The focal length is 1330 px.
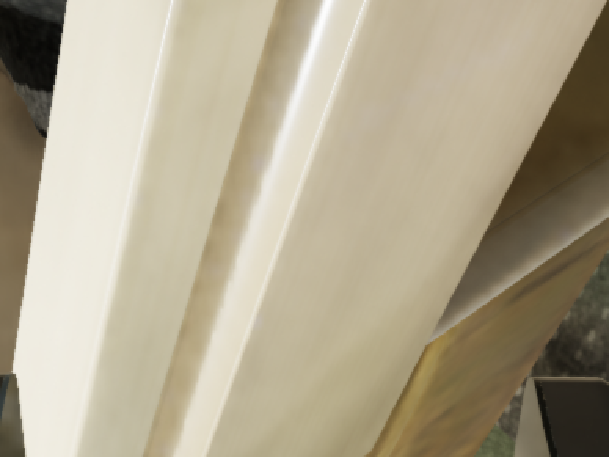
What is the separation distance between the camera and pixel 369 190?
0.251m

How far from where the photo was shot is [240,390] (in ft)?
0.900

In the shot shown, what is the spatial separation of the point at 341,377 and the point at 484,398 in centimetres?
66.2

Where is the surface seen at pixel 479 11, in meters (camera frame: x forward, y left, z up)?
(0.231, -0.030, 0.037)

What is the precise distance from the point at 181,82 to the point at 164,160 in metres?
0.015

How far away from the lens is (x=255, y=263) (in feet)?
0.797

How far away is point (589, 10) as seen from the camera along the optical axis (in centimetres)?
27.5

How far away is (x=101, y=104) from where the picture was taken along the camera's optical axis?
178 millimetres

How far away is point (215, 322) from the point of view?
0.847 ft

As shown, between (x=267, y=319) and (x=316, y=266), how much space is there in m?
0.014

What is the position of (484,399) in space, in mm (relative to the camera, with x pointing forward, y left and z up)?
(974, -131, -124)

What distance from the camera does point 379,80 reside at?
21.9cm

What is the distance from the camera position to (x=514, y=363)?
959 mm

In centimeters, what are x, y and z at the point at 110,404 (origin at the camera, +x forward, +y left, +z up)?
(22.7, 3.3, -3.0)

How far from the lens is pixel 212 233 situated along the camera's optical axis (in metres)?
0.238

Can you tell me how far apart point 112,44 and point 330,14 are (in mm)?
43
